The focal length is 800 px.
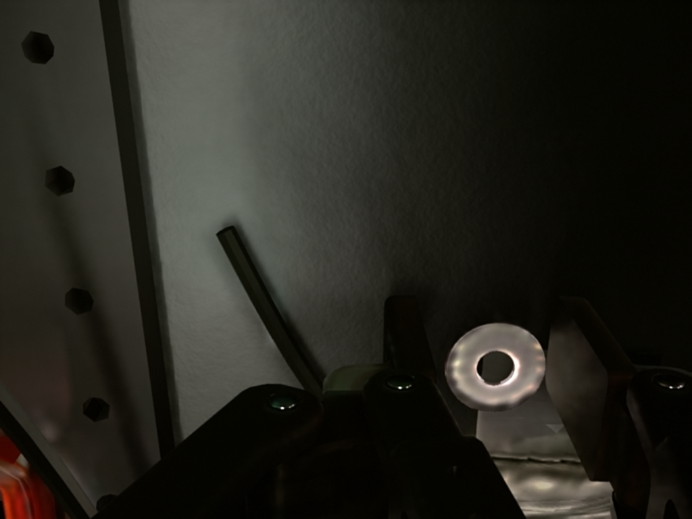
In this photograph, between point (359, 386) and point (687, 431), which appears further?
point (359, 386)

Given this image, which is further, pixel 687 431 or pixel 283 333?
pixel 283 333

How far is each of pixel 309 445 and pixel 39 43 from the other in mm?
96

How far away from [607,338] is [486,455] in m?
0.057

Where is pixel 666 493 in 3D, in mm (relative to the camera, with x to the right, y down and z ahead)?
(41, 30, 103)

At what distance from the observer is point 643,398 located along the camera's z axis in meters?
0.122

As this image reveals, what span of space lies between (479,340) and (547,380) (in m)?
0.017

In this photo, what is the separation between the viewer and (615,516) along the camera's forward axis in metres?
0.132

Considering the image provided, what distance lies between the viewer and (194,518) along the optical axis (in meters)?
0.096

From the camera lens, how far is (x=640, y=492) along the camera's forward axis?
0.128 metres

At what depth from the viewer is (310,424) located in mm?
116

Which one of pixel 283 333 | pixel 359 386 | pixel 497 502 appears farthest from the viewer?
pixel 283 333

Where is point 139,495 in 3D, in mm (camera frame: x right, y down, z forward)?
(-25, 29, 99)

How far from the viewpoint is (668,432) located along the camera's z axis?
11.2 centimetres

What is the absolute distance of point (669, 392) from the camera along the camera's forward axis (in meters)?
0.123

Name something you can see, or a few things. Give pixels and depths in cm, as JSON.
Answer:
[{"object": "washer", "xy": [503, 334], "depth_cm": 17.9}]

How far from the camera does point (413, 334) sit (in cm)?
14.9

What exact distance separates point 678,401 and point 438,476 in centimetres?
4.7
